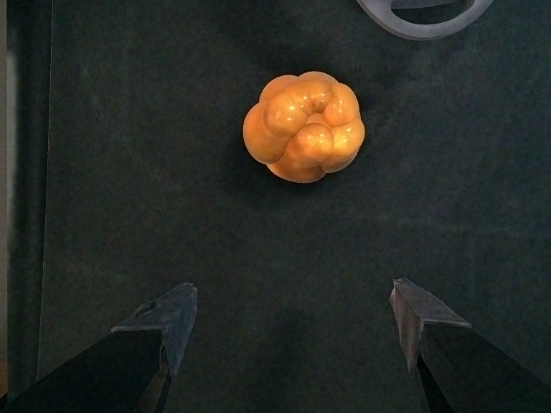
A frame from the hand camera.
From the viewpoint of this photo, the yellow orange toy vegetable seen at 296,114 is 149 mm away.
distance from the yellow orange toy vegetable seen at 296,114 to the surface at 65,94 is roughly 123 mm
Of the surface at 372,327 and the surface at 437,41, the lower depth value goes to the surface at 437,41.
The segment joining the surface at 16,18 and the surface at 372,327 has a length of 226 mm.
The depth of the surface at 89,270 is 232 mm.
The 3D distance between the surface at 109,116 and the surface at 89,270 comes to 80 mm.
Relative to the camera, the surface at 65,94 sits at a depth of 210 mm.
